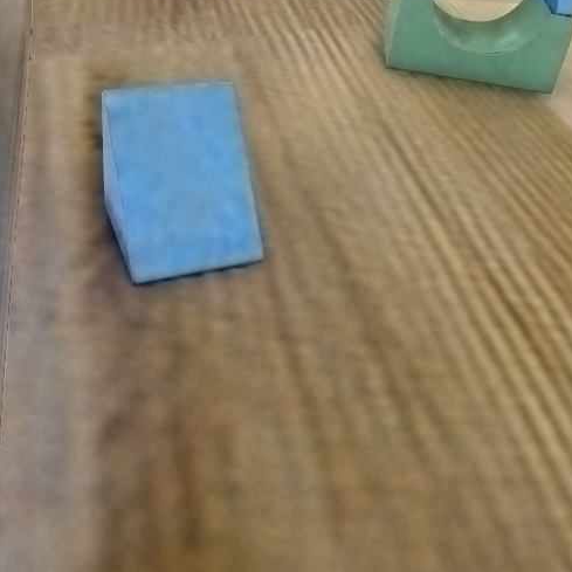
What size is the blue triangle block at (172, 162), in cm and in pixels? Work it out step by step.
Physical size ~ 4.1 cm
Endpoints: (159, 86), (192, 273)
Size in the image = sqrt((192 - 159)**2 + (273 - 86)**2) = 190 px
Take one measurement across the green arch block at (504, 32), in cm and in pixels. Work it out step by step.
Physical size ~ 6.5 cm
Endpoints: (387, 13), (569, 44)
Size in the image = sqrt((569 - 387)**2 + (44 - 13)**2) = 185 px
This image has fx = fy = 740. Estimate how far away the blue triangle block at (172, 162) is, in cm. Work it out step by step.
Depth = focal length * physical size / size in the image = 740 * 4.1 / 190 = 16.0 cm
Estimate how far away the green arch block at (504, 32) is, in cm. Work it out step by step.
Depth = focal length * physical size / size in the image = 740 * 6.5 / 185 = 26.0 cm
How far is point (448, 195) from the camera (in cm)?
20.2
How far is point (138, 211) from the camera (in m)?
0.155
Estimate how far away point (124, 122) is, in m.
0.156
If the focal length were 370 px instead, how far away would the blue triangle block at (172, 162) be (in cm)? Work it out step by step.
Depth = focal length * physical size / size in the image = 370 * 4.1 / 190 = 8.0 cm
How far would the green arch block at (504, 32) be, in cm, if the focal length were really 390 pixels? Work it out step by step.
Depth = focal length * physical size / size in the image = 390 * 6.5 / 185 = 13.7 cm
